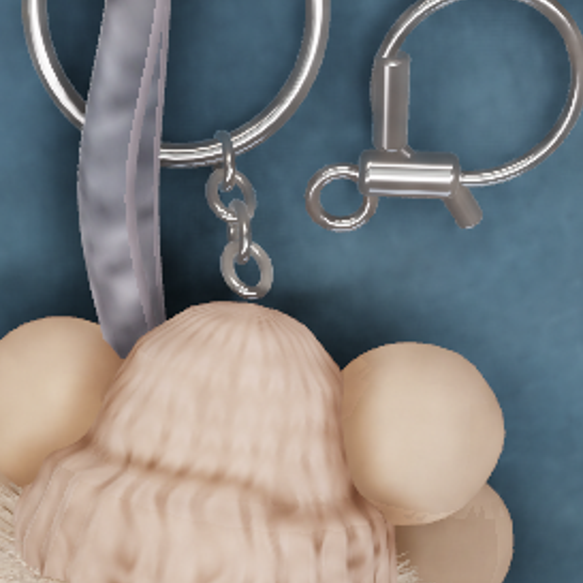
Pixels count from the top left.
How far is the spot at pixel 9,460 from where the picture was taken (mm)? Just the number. 116
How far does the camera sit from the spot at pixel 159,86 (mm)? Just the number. 123
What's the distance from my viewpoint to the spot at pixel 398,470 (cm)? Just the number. 11.2
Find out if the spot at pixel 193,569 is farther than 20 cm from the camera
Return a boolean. false
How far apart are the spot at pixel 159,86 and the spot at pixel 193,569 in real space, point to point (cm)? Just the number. 4.6
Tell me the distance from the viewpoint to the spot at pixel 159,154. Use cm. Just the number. 12.5
